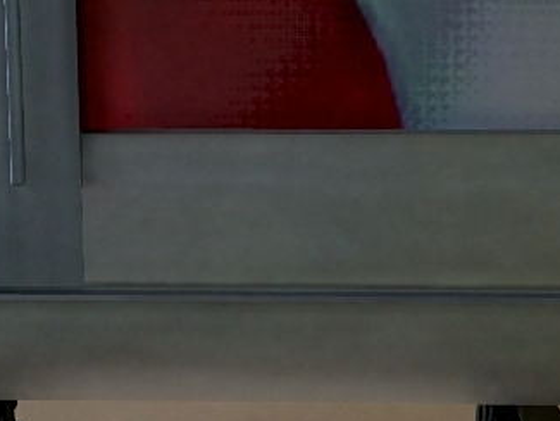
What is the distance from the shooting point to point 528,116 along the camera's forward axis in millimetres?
124

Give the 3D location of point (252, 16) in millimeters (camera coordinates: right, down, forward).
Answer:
(-3, -21, 123)

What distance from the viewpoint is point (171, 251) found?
0.125 m

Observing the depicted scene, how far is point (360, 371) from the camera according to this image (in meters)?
0.127

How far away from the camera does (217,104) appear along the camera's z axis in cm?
12.5

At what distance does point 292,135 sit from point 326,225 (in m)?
0.010

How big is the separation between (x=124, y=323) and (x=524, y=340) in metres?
0.044

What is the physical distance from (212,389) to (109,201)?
25 millimetres

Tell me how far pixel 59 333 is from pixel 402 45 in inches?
1.94

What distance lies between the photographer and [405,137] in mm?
123

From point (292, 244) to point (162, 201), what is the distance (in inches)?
0.58

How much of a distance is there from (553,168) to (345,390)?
0.034 m

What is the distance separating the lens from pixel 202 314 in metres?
0.125

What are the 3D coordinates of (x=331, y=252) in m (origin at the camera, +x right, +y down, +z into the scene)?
(0.006, 0.005, 0.124)

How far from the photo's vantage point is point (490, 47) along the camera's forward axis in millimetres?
123

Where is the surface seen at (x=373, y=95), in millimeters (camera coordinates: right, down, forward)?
(10, -12, 124)

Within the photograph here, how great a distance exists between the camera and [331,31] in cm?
12.3

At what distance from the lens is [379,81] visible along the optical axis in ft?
0.406
